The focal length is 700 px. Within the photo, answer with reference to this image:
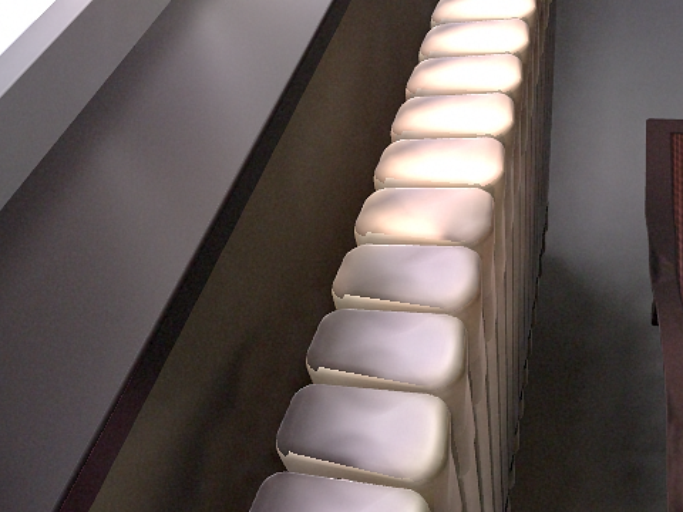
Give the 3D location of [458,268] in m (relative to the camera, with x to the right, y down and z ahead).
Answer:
(0.076, 0.008, 0.454)

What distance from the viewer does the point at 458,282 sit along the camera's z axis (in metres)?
0.45

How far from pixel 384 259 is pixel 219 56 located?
0.601ft

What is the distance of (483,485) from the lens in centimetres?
63.2

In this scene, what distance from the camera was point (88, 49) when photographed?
0.47 meters

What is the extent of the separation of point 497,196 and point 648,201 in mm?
493

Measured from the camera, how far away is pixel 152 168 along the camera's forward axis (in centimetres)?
41.1

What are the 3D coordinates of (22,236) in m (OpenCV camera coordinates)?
(-0.182, -0.011, 0.390)

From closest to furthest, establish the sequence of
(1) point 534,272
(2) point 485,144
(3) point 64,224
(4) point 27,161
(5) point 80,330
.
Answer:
(5) point 80,330 → (3) point 64,224 → (4) point 27,161 → (2) point 485,144 → (1) point 534,272

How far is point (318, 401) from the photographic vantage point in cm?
40.4

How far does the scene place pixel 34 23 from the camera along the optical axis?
0.46m

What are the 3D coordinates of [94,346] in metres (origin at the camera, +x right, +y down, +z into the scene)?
(-0.117, 0.043, 0.325)

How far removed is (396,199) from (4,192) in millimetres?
260

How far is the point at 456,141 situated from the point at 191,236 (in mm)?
255

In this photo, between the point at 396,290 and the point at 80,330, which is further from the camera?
the point at 396,290

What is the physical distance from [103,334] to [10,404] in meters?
0.05

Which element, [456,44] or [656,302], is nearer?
[456,44]

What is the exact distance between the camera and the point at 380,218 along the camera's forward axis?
497 mm

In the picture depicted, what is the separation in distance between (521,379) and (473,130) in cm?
58.9

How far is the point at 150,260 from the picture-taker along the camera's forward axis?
0.36 meters

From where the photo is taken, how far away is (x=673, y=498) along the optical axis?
670 mm

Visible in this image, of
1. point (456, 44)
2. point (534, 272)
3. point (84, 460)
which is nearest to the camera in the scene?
point (84, 460)

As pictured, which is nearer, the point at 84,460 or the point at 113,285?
the point at 84,460
